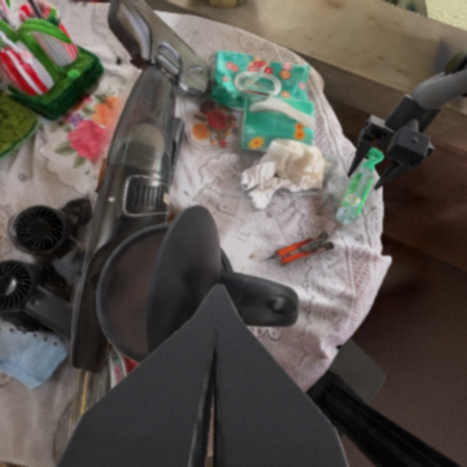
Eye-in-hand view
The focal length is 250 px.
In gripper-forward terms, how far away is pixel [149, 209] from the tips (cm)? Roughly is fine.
Looks like 26 cm.
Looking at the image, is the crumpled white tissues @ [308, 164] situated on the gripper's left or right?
For the crumpled white tissues @ [308, 164], it's right.
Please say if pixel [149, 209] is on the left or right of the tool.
Should be left.
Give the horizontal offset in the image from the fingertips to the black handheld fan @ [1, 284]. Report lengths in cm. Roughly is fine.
35 cm left, approximately.
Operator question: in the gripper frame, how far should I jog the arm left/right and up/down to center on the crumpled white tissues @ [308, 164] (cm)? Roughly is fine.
Move the gripper 15 cm right and 2 cm down.
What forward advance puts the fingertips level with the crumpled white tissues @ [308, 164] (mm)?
Close to 372 mm.
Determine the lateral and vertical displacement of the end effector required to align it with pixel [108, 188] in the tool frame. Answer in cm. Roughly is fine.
The in-plane displacement from the gripper axis to pixel [108, 188] amounts to 18 cm left and 3 cm down.
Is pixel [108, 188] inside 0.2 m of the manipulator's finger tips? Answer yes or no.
no
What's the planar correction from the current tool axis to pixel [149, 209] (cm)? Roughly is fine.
In gripper coordinates, pointing the fingers straight at pixel [149, 209] calls for a shift of 12 cm left and 6 cm down.
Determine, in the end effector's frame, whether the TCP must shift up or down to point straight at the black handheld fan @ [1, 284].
In the end effector's frame, pointing straight at the black handheld fan @ [1, 284] requires the gripper to move down.
